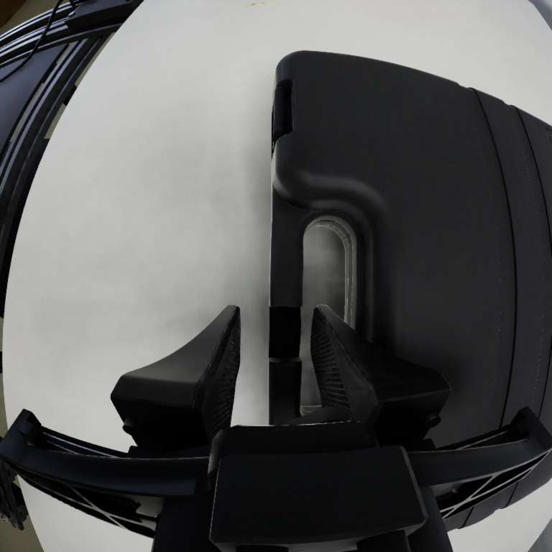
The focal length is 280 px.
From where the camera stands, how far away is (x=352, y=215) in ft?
0.366

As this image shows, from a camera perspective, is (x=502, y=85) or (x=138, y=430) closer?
(x=138, y=430)

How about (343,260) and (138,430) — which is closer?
(138,430)

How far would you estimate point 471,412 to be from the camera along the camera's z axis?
89 millimetres

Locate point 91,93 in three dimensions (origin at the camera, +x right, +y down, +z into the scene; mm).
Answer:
(-156, -155, 159)

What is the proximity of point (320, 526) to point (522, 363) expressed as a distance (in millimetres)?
138

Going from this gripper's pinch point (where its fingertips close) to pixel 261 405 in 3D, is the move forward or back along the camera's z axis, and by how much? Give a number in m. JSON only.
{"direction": "forward", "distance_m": 0.022}

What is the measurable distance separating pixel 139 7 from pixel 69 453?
36.8cm

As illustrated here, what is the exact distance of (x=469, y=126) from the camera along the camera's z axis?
9.8 centimetres

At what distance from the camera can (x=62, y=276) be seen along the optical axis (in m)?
0.149

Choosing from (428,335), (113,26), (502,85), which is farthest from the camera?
(113,26)

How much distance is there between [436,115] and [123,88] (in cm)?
21.8

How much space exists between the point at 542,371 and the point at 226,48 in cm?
30.1

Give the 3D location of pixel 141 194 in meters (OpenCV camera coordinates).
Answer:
(-0.084, -0.051, 0.153)

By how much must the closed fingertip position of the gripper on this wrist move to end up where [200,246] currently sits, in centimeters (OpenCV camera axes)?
(-4.3, -3.8, 2.8)

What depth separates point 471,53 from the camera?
168 millimetres

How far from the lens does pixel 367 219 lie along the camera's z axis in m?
0.103

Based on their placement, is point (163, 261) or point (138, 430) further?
point (163, 261)

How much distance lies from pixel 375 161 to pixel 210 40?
0.187 meters

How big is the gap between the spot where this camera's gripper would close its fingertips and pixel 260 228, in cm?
5.6

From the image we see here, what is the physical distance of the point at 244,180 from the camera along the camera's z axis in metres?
0.154

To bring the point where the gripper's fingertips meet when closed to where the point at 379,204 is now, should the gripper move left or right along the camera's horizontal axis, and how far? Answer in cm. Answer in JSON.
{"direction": "right", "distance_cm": 3.8}

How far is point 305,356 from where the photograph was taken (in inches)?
5.83

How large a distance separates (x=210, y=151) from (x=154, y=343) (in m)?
0.121

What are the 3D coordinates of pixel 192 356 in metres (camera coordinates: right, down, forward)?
(-0.024, 0.023, 0.074)

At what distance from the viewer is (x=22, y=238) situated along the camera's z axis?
5.93 inches

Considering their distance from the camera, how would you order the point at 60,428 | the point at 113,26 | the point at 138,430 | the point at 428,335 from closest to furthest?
the point at 138,430 → the point at 428,335 → the point at 60,428 → the point at 113,26
